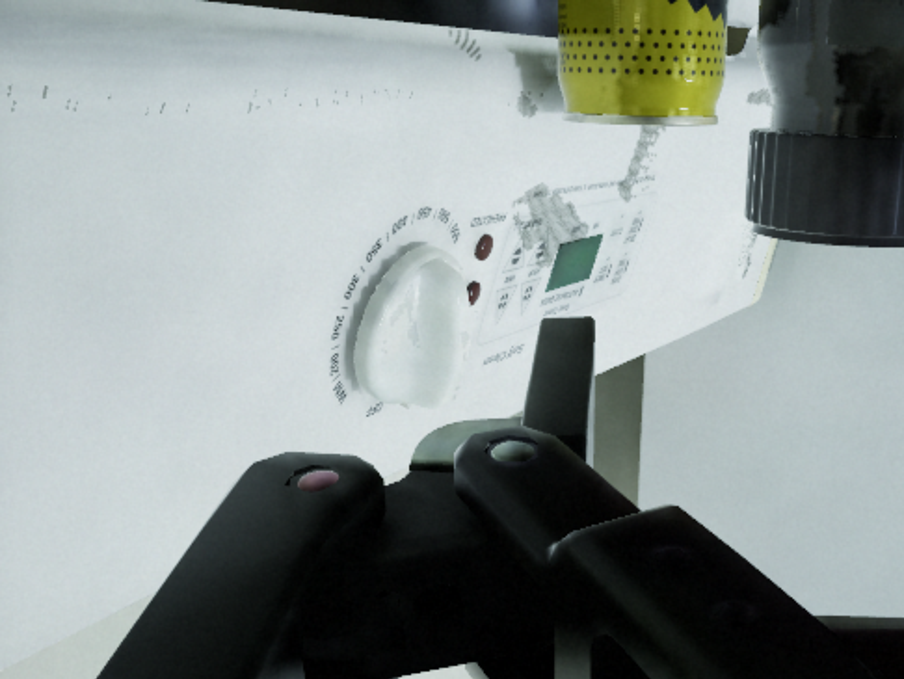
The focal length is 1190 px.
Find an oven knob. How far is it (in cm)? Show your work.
Location: (430, 311)
Endpoints: (398, 403), (437, 247)
Apparent size = sqrt((437 - 398)^2 + (403 - 247)^2) = 161 px
True size ≈ 5.2 cm
Distance = focal length * true size / apparent size = 1190 * 5.2 / 161 = 38.4 cm
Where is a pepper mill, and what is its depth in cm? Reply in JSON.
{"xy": [864, 88], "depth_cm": 18.4}
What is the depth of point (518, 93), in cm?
39.3
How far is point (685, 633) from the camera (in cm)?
8.5
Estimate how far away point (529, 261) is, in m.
0.460
